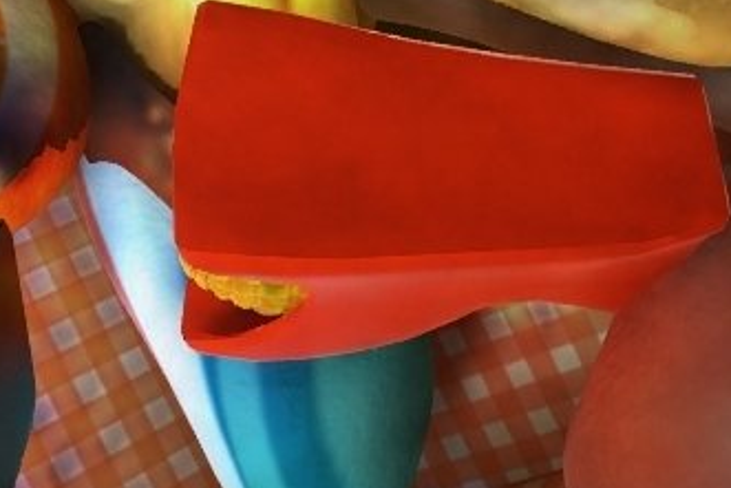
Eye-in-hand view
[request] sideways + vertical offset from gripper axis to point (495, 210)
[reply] Right by 0.004 meters / down by 0.019 meters
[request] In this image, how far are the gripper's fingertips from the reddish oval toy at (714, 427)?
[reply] Roughly 0.077 meters
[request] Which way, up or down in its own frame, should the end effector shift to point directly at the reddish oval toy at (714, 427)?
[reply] Down
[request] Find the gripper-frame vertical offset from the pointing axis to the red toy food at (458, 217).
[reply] Down by 0.019 meters
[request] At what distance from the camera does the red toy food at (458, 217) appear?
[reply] Roughly 0.176 meters
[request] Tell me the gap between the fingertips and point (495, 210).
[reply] Roughly 0.039 meters
